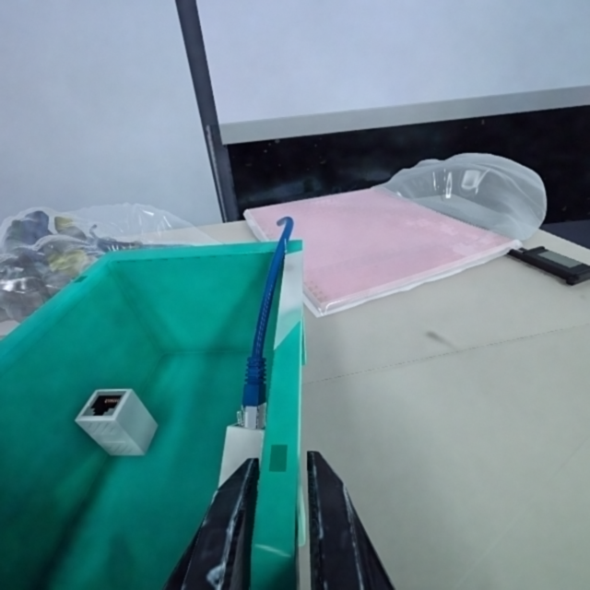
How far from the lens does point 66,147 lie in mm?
592

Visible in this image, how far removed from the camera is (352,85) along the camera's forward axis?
631 mm

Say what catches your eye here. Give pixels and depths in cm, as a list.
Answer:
- light grey coupler (118, 420): 12.7 cm
- blue cable (253, 417): 11.8 cm

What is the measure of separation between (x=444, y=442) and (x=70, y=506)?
209mm

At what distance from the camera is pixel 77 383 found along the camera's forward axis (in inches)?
5.26

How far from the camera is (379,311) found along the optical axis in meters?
0.300

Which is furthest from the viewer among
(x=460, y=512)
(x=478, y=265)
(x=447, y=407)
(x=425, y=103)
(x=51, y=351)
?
(x=425, y=103)

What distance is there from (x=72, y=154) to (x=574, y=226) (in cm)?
168.5

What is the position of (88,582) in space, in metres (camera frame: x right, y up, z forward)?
(-0.080, -0.111, 0.108)

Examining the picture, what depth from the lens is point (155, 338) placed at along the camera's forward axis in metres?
0.194

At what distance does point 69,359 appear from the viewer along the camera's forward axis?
13.1 centimetres

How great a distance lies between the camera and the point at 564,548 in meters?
0.140

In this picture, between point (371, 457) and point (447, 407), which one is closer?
point (371, 457)

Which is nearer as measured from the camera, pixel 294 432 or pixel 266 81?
pixel 294 432

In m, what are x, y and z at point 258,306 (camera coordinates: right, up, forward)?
(-0.023, -0.007, 0.176)

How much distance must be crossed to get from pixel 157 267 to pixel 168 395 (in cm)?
7.9

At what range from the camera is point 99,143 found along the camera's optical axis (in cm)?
60.4

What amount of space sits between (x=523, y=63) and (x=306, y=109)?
0.509 meters
